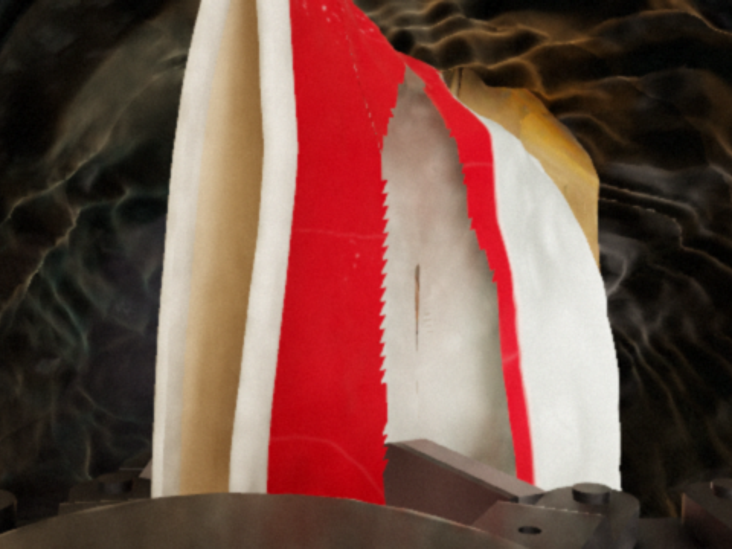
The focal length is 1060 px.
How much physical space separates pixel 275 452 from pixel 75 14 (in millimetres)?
134

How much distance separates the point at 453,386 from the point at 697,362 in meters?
0.186

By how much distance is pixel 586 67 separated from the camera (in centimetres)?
31.9

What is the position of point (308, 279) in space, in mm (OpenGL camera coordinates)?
(-7, -1, -136)

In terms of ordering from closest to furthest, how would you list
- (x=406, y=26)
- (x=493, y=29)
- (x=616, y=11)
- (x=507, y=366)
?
(x=507, y=366) → (x=616, y=11) → (x=493, y=29) → (x=406, y=26)

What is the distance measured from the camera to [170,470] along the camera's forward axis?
13.2 centimetres

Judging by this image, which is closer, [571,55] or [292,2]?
[292,2]

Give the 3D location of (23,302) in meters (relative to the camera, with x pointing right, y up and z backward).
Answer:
(-0.097, -0.008, -0.295)

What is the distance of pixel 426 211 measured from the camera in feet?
0.664

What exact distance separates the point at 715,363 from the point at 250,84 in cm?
26.2

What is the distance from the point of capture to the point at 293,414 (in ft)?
0.449

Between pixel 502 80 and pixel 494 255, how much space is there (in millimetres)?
199

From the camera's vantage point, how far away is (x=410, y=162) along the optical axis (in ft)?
0.666

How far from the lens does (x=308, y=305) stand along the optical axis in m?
0.136

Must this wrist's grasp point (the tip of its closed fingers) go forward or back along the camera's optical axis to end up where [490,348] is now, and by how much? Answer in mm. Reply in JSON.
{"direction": "forward", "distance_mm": 22}

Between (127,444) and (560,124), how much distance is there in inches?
7.44

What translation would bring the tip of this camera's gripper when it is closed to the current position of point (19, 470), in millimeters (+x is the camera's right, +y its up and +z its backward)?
(-83, -16, -103)

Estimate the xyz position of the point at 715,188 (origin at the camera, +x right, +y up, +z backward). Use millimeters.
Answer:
(105, 26, -322)

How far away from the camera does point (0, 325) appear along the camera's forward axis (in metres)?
0.274

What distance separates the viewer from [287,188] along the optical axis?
0.404 feet

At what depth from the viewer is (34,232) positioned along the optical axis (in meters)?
0.284

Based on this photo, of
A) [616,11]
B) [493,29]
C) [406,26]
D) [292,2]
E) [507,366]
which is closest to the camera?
[292,2]

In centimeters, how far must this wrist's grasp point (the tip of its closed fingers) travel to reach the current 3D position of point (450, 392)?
3.8

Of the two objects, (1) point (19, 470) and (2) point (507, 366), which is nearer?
(2) point (507, 366)

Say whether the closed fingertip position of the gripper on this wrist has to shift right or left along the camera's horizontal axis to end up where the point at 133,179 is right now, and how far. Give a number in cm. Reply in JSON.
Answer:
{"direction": "left", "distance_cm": 6.5}

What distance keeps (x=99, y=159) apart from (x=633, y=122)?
164 mm
